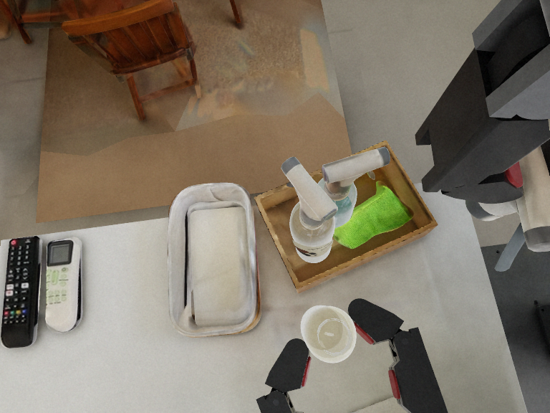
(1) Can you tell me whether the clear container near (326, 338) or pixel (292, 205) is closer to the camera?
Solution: clear container near (326, 338)
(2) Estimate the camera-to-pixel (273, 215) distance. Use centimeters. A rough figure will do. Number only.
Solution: 67
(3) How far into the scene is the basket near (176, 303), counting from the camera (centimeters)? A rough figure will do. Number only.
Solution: 59
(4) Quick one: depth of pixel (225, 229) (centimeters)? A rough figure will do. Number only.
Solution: 65
